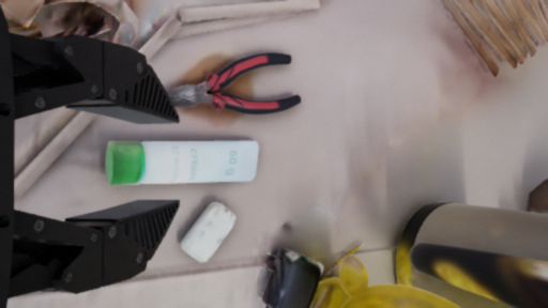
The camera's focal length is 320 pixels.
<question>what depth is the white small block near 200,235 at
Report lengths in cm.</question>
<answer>27.1</answer>
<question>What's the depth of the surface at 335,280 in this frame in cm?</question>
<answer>34.1</answer>
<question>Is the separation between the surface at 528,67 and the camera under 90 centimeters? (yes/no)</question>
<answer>yes</answer>
